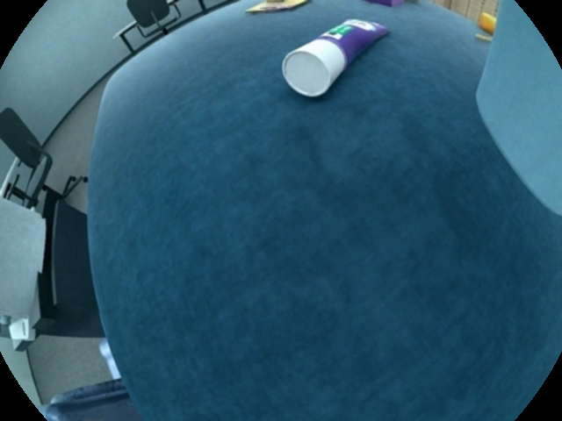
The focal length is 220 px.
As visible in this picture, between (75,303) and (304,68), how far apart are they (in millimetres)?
295

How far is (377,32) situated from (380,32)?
0.48 inches

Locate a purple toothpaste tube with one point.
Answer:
[349, 35]

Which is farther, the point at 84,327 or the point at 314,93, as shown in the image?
the point at 84,327

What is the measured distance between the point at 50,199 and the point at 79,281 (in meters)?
0.12

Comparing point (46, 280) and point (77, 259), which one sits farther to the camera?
point (77, 259)

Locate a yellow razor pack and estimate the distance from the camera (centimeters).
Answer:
(293, 3), 24.2 centimeters

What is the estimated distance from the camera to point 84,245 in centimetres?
19.6

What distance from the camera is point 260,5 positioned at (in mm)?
266

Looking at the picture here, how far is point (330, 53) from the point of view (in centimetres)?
10.5

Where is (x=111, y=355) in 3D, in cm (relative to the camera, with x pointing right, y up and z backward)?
(-51.7, -44.2, -40.7)

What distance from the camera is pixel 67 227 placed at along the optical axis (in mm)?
175

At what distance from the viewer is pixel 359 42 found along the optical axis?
12.6 cm

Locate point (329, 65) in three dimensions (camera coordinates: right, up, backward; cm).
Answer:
(2.8, 8.4, -10.4)

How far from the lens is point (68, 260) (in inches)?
6.16

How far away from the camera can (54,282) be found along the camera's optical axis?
0.12 metres

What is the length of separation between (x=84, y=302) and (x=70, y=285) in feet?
0.08

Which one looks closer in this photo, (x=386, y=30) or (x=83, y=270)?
(x=386, y=30)

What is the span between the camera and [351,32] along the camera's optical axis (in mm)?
119
